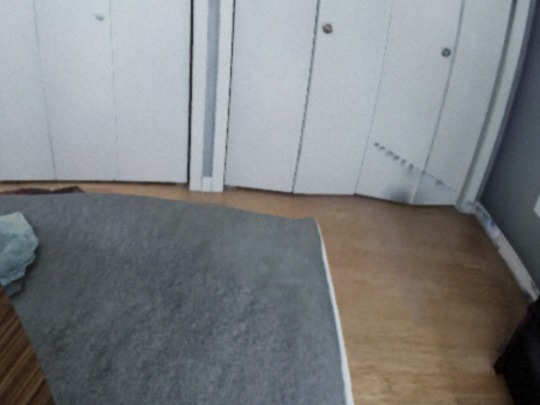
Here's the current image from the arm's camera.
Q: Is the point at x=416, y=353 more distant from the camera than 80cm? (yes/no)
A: yes
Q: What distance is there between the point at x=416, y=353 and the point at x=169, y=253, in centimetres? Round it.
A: approximately 105cm
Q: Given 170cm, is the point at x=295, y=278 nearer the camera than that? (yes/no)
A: yes
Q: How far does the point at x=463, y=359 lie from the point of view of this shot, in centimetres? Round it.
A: approximately 151cm
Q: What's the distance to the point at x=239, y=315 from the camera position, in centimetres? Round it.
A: approximately 89cm
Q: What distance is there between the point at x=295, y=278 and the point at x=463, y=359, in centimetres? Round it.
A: approximately 96cm
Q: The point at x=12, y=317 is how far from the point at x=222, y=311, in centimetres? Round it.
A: approximately 71cm
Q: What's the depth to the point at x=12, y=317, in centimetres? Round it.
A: approximately 21cm
